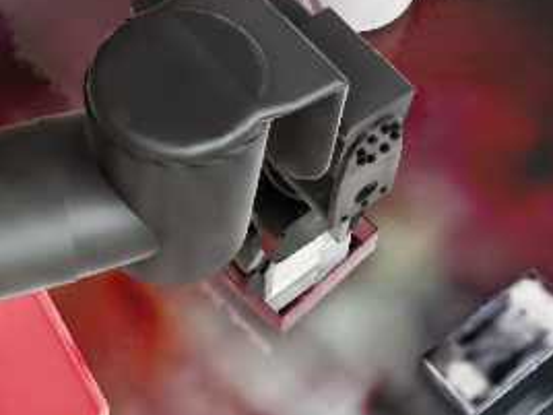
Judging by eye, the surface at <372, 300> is 82.7 cm from the camera.
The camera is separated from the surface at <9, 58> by 90.9 cm.
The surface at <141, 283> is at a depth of 82.7 cm.
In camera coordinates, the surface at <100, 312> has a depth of 81.7 cm.
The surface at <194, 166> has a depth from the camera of 44.5 cm.
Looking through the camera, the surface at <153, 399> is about 79.0 cm away.
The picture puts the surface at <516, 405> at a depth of 78.5 cm.
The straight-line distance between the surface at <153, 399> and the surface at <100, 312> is 7.6 cm.
